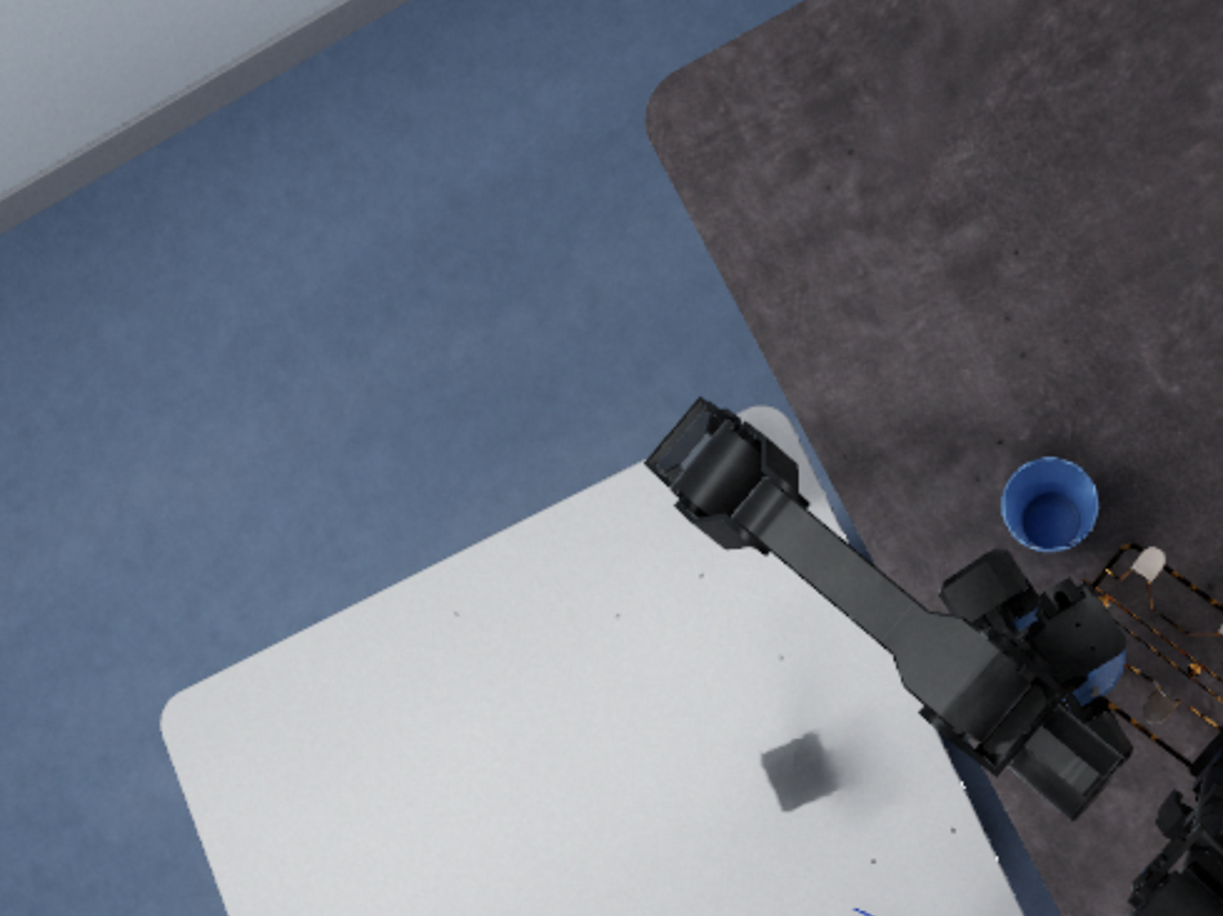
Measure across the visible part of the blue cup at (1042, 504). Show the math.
True size ~ 8.5 cm
Edges: (1000, 504), (1098, 504)
Apparent size = 1098 - 1000 = 98 px
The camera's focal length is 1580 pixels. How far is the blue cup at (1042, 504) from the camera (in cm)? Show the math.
Depth = focal length * true size / apparent size = 1580 * 8.5 / 98 = 137.0 cm
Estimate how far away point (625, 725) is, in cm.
153.1
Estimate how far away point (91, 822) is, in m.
2.441
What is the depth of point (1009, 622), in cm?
120.9
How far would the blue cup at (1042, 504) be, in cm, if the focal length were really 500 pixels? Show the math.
Depth = focal length * true size / apparent size = 500 * 8.5 / 98 = 43.4 cm
